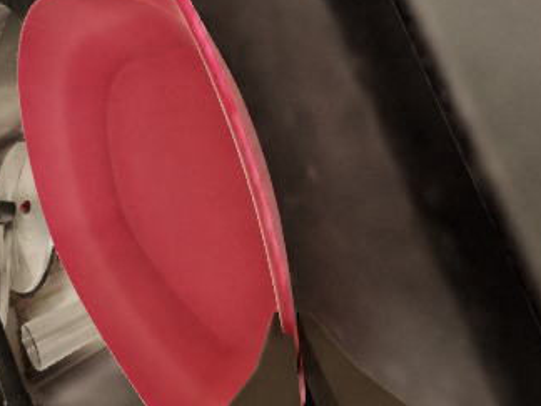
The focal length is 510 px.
> Quick one: the drinking glass near (45,350) or pixel (99,71), which is farther out from the camera?
The drinking glass near (45,350).
> hey which is further back, pixel (257,169) or the red plate near (97,74)
The red plate near (97,74).
> Depth estimate for pixel (234,226), please. Roughly is fine.
7 in.
> Check whether pixel (117,303) lies at a greater depth than pixel (70,57).
Yes.
> Find the distance between pixel (114,370) and the camera. Roughly is fine.
24 in.
